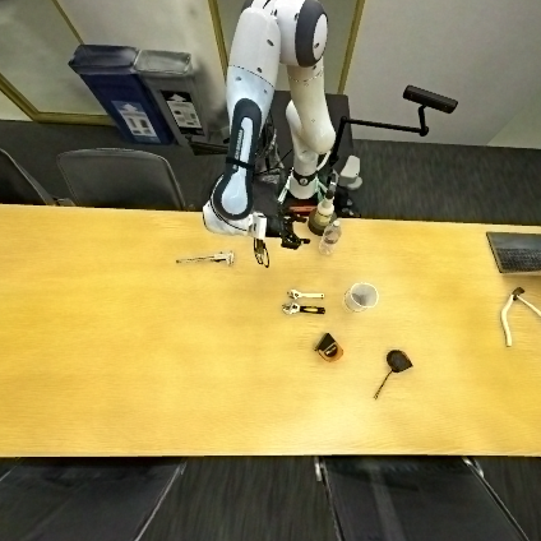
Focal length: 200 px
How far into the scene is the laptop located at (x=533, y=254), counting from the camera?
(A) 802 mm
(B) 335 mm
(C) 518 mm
A
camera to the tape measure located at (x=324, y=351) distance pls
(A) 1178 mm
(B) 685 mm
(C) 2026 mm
B
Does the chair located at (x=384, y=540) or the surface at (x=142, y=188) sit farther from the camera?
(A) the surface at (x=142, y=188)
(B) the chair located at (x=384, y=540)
A
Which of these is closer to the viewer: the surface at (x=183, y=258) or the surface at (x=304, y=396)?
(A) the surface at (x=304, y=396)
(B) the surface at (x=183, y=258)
A
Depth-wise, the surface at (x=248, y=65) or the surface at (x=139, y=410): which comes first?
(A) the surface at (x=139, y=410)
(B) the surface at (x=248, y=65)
B
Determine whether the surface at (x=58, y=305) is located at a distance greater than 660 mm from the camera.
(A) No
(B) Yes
B
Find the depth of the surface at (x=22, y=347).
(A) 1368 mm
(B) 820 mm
B
